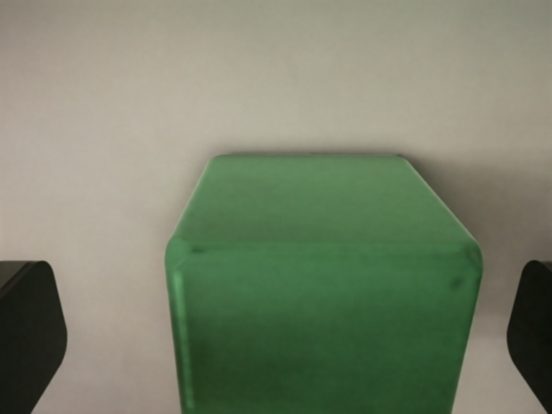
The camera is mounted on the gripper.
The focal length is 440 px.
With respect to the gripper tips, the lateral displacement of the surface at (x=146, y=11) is 3 centimeters to the left.
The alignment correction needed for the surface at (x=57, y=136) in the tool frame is 5 centimeters to the left and 2 centimeters up.
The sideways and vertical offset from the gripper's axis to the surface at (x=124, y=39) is 4 centimeters to the left and 4 centimeters up.
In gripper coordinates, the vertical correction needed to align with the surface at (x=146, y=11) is 5 centimeters up.
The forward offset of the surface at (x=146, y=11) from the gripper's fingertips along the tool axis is 3 centimeters.
